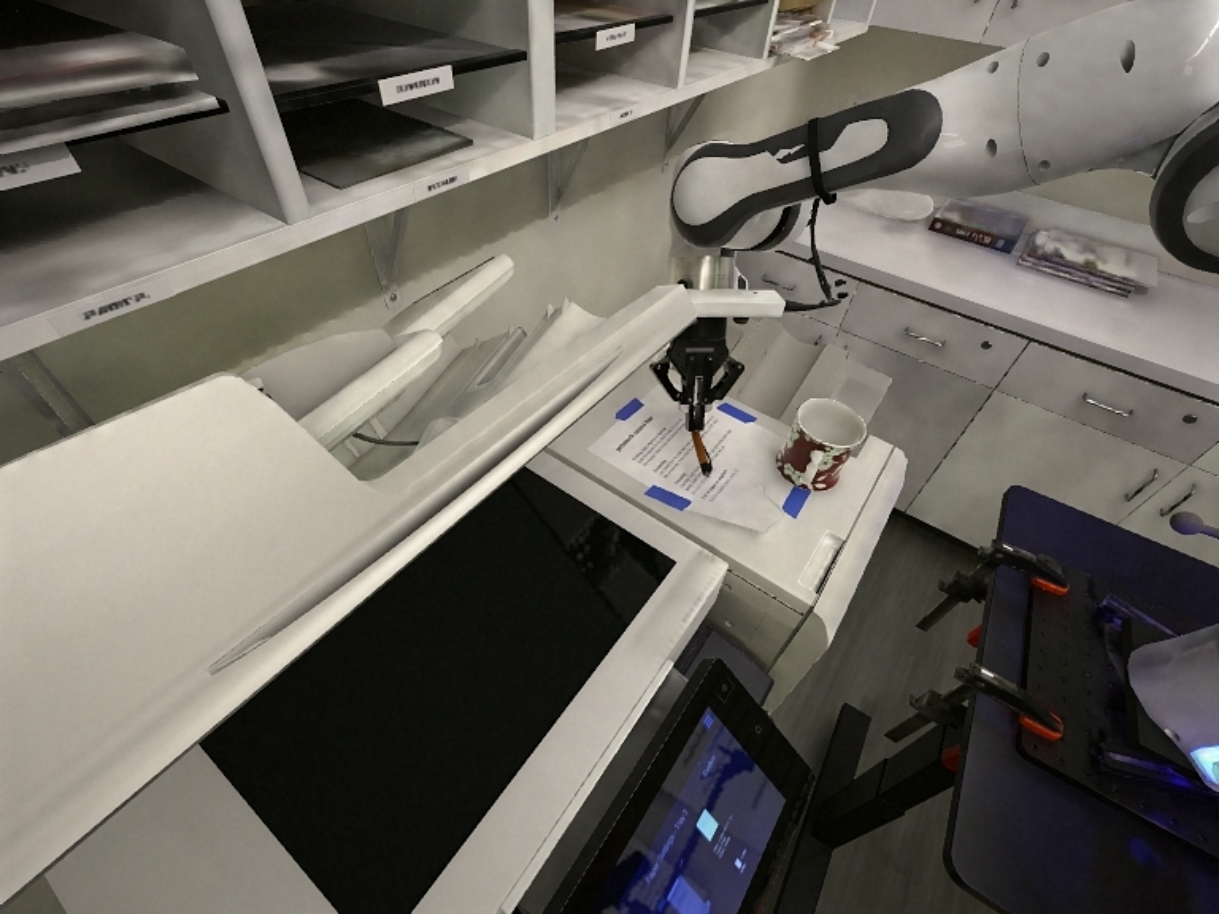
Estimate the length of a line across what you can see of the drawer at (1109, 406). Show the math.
Real size ≈ 15.9 cm
Edges: (1101, 429), (1123, 373)
Size in pixels = √((1123 − 1101)² + (429 − 373)²) = 60 px
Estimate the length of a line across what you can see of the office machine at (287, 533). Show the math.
Real size ≈ 12.6 cm
Edges: (168, 393), (353, 611)
Size in pixels = √((353 − 168)² + (611 − 393)²) = 286 px
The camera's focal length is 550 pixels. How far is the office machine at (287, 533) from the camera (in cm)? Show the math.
Depth = focal length × real size / size in pixels = 550 × 12.6 / 286 = 24.2 cm
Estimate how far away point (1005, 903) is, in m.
0.508
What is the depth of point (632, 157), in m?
1.193
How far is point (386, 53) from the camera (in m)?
0.441
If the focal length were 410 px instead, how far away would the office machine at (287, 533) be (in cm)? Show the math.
Depth = focal length × real size / size in pixels = 410 × 12.6 / 286 = 18.1 cm
